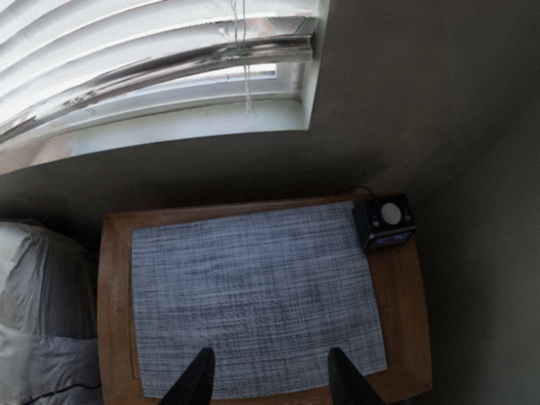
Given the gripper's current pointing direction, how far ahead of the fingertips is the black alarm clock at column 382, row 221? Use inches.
Still 11.8 in.

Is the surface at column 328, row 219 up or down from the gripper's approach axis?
In the gripper frame, the vertical direction toward the surface at column 328, row 219 is down.

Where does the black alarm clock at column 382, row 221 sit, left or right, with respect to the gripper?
The answer is right.

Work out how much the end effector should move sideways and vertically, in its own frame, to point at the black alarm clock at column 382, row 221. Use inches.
Move the gripper 7.4 in right and 3.3 in down.

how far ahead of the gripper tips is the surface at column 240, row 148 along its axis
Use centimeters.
It's 39.9 cm.

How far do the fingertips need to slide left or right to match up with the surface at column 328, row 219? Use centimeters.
Estimate: 10.8 cm right.

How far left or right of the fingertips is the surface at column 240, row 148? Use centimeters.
About 5.5 cm left, I think.

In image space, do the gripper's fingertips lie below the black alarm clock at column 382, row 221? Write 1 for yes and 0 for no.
1.

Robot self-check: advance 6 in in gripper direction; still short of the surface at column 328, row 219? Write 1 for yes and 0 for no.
1

